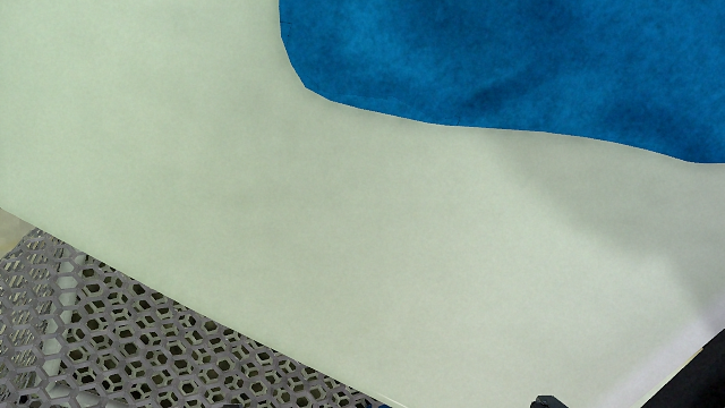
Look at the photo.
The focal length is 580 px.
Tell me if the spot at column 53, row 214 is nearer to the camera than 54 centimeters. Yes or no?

yes

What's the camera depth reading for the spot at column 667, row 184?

approx. 21.7 centimeters

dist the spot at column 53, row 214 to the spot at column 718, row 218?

approx. 25.6 centimeters

